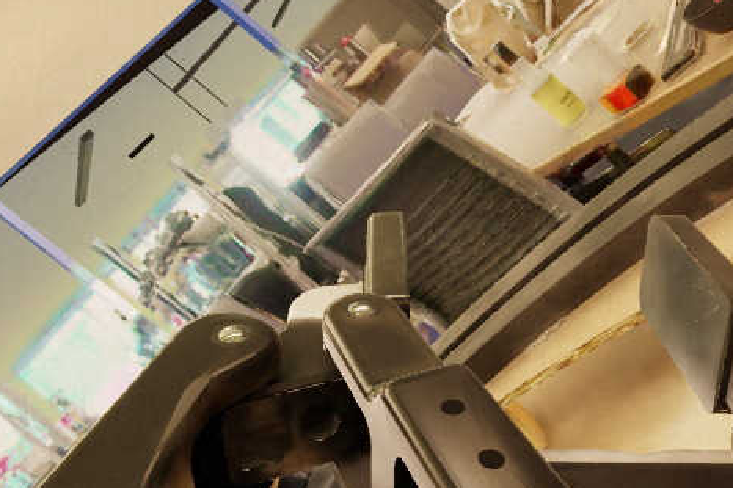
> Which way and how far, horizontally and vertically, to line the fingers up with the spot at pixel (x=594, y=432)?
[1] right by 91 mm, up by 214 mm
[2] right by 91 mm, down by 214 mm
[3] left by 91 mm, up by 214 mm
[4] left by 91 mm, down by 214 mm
[2] right by 91 mm, down by 214 mm
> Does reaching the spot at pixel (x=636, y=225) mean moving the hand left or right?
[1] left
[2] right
[2] right
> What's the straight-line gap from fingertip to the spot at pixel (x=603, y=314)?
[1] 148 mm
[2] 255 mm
[2] 255 mm
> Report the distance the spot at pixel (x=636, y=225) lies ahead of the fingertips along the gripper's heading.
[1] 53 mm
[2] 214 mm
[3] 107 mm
[2] 214 mm
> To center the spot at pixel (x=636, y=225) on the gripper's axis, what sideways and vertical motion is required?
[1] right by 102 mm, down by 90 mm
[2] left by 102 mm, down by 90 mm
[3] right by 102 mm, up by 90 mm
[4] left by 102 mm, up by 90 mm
[1] right by 102 mm, down by 90 mm
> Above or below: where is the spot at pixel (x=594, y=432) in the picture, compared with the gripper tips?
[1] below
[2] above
[1] below
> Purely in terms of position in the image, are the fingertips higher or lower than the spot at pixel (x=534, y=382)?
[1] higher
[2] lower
[1] higher
